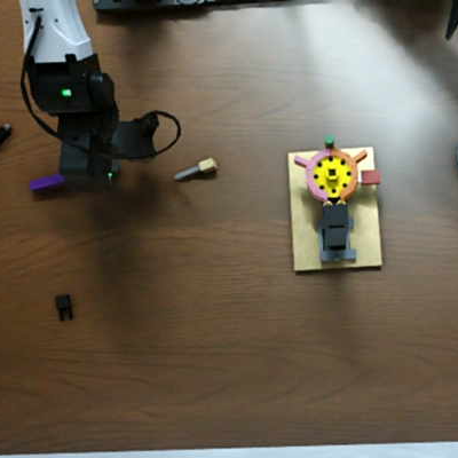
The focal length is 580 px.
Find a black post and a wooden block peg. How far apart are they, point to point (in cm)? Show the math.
Black post: pixel (333, 212), depth ≈ 72.3 cm
Wooden block peg: pixel (207, 167), depth ≈ 95.6 cm
Offset across the image ≈ 21.2 cm
Depth offset = 95.6 − 72.3 = 23.3 cm
Straight-line distance = √(offset across the image² + depth offset²) = √(21.2² + 23.3²) = 31.5 cm
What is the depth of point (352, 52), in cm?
100.0
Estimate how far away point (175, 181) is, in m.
0.98
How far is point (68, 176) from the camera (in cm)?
71.1
